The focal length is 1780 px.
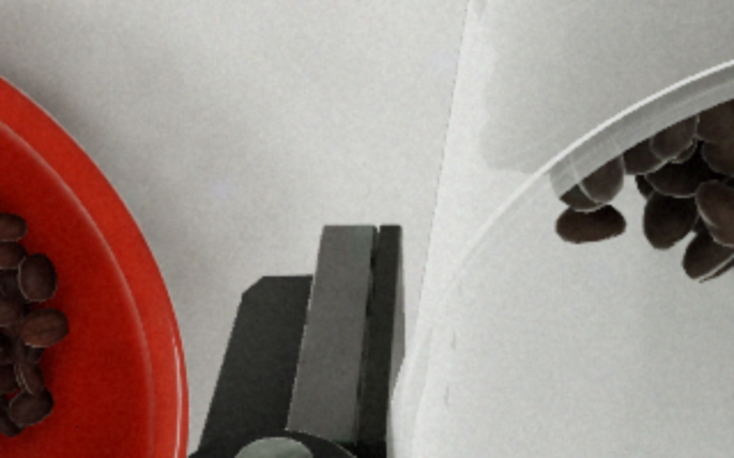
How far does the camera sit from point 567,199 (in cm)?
18.7

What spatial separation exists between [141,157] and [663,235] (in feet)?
0.698

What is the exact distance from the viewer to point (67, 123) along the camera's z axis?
1.301 ft

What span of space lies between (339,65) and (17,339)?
0.091 m

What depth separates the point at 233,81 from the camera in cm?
39.2

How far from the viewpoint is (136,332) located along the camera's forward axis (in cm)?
36.4

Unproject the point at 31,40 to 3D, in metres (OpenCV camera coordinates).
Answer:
(-0.072, -0.041, 0.391)

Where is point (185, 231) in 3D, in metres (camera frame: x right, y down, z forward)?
(-0.040, 0.000, 0.404)

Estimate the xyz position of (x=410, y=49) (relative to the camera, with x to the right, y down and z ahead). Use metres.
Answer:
(0.009, -0.039, 0.388)

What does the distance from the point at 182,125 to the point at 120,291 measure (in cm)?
4.6

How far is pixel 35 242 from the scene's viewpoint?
0.392 meters

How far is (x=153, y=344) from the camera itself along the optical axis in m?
0.351

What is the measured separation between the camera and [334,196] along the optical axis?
399mm

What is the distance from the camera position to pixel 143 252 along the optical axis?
346mm

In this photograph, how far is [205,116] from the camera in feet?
1.295
